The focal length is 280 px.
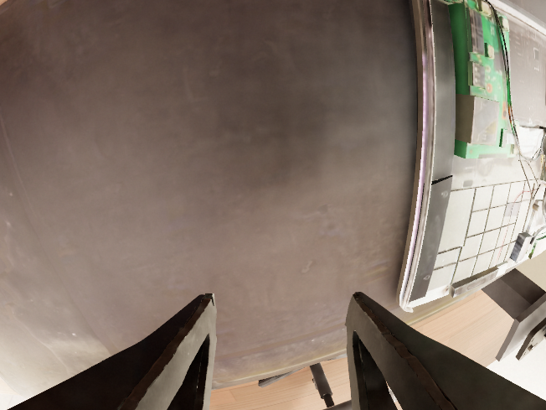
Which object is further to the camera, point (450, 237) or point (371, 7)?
point (450, 237)

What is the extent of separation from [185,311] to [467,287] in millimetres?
218

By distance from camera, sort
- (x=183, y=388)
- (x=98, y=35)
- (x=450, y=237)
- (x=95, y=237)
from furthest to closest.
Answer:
(x=450, y=237) > (x=95, y=237) > (x=98, y=35) > (x=183, y=388)

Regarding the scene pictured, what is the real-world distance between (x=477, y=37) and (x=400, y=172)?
3.64 inches

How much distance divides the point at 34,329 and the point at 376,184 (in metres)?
0.256

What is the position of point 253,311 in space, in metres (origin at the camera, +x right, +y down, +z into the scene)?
(-0.012, 0.067, 0.169)

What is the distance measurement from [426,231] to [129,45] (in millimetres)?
189

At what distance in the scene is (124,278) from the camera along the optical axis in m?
0.144

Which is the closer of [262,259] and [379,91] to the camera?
[379,91]

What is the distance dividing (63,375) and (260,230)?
215 millimetres

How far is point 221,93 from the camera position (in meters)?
0.121

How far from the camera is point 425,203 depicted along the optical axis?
147mm

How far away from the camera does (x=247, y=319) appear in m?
0.171

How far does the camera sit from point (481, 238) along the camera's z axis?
0.585 ft

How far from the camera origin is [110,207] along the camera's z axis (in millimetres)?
129

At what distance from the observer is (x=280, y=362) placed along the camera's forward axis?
194 mm

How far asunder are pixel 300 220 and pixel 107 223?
103 millimetres

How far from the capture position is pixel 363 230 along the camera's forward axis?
0.163 meters

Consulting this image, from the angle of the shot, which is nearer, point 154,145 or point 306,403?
point 154,145

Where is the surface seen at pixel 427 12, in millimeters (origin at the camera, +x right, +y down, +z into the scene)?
(79, -99, 108)

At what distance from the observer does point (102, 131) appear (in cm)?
11.5

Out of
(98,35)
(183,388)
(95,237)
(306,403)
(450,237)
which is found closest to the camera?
(183,388)

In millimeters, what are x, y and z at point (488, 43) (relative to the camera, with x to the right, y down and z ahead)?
(122, -93, 111)
